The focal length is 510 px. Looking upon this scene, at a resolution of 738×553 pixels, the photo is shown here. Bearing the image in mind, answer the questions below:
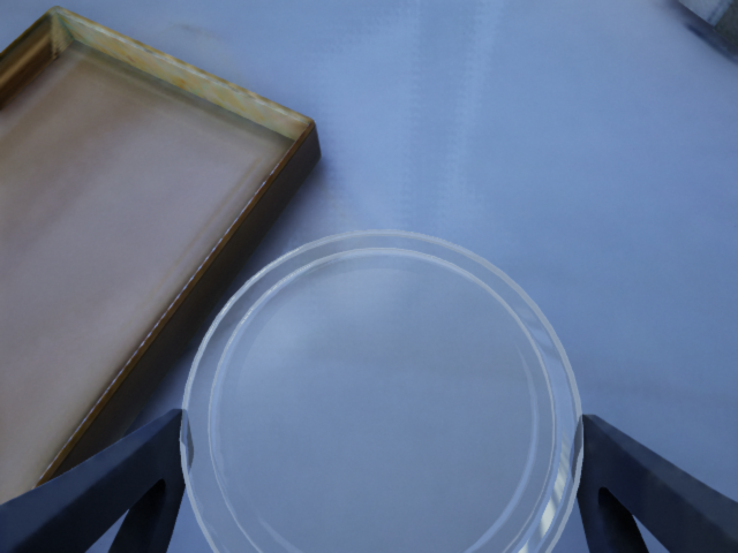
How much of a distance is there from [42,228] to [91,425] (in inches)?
3.57

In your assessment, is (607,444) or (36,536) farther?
(607,444)

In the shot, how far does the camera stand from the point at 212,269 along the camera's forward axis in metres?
0.178

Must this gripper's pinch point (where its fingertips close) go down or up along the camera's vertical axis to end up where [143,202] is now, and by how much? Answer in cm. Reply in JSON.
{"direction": "up", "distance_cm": 6.5}

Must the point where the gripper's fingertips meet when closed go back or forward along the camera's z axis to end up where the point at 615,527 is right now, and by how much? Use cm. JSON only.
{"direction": "back", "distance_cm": 1.7}

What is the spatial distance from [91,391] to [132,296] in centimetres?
3.5

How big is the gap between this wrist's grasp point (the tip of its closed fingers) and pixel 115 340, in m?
0.116

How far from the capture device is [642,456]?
88mm

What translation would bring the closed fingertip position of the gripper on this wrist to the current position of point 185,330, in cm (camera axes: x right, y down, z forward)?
(-6.7, -1.6, 6.6)

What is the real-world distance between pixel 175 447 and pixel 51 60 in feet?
0.706

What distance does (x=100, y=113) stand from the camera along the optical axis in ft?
0.735

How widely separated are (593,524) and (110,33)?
25.0 cm

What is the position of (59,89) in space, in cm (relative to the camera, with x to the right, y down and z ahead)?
(-13.9, -8.4, 23.0)

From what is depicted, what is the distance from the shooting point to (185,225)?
201 mm

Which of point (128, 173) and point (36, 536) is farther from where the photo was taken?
point (128, 173)

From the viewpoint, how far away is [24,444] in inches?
6.67

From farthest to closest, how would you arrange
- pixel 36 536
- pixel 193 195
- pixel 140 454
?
pixel 193 195 → pixel 140 454 → pixel 36 536

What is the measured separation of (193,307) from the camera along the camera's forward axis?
17.8 centimetres

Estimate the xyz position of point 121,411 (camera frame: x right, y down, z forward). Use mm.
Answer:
(-80, 44, 167)

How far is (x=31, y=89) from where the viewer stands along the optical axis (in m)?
0.230

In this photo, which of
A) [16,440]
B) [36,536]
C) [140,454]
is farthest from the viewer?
[16,440]

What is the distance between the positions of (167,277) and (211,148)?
0.196ft

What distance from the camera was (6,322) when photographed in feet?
0.612

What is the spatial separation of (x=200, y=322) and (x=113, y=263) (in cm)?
4.2

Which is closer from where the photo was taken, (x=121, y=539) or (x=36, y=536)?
(x=36, y=536)

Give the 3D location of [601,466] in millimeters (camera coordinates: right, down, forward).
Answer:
(45, 36, 98)

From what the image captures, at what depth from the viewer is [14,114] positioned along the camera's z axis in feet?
0.738
